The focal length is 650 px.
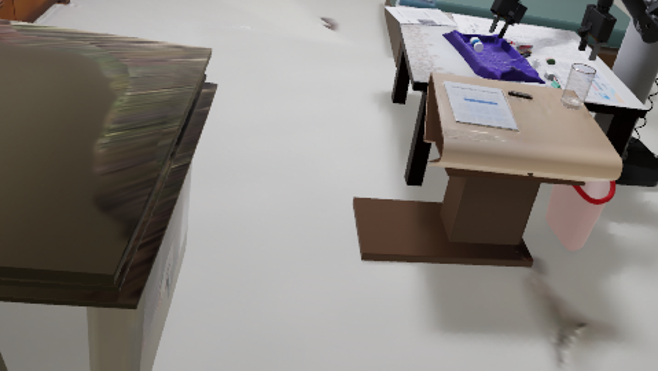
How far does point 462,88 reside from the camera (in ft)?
6.674

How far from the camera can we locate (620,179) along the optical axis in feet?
8.506

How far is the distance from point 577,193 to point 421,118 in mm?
599

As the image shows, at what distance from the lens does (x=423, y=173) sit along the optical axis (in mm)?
2412

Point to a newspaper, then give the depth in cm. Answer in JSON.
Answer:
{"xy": [480, 102], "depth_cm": 196.3}

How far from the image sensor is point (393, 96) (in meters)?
3.021

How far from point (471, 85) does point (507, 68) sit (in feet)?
1.318

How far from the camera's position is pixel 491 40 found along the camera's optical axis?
2.577 m

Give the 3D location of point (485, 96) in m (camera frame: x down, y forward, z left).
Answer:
(-0.280, 2.004, -0.494)

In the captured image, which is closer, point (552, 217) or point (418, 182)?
point (552, 217)

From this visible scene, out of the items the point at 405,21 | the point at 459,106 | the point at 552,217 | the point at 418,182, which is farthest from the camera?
the point at 405,21

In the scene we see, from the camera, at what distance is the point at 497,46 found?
2572 mm

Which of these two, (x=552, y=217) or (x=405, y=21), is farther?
(x=405, y=21)

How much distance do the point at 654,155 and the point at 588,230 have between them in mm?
951

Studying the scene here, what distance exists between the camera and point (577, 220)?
2.113 meters

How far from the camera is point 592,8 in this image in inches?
79.25

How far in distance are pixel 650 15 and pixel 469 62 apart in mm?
644

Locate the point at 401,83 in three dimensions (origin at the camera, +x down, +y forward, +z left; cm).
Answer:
(-47.4, 297.5, -33.7)

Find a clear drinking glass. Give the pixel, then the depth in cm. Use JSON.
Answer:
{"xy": [580, 72], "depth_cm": 196.1}

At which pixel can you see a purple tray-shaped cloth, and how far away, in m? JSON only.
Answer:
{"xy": [492, 55], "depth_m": 2.472}
